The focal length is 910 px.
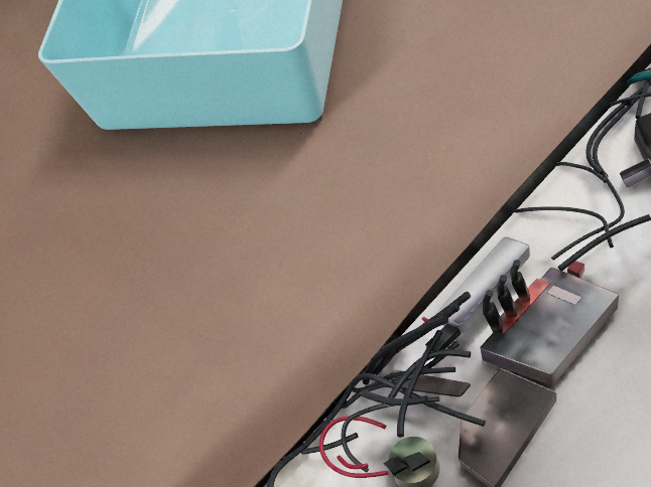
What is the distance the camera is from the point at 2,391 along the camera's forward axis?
761 millimetres

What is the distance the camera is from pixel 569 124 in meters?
0.780

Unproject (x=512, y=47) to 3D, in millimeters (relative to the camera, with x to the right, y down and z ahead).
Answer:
(173, -181, 843)

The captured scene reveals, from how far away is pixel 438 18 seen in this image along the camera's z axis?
2.904ft

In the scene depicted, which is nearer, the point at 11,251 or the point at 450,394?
the point at 450,394

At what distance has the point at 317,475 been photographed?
66.9 centimetres

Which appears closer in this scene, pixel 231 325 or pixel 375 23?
pixel 231 325

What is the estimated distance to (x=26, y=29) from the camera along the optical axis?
1.012 meters

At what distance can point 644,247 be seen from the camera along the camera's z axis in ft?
2.333

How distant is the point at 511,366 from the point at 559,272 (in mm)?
85

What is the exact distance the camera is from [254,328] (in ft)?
2.423

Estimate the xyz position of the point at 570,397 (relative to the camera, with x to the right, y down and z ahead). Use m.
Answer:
(0.181, 0.114, 0.656)

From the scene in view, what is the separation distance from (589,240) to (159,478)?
0.384 metres

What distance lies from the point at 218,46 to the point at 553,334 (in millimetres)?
460

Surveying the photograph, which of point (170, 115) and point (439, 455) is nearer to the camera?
point (439, 455)

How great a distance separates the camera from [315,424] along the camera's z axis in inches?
27.71

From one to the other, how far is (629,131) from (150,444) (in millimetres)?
476

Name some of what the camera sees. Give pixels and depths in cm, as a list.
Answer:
- green-grey cylinder [414, 473]: 63.2 cm
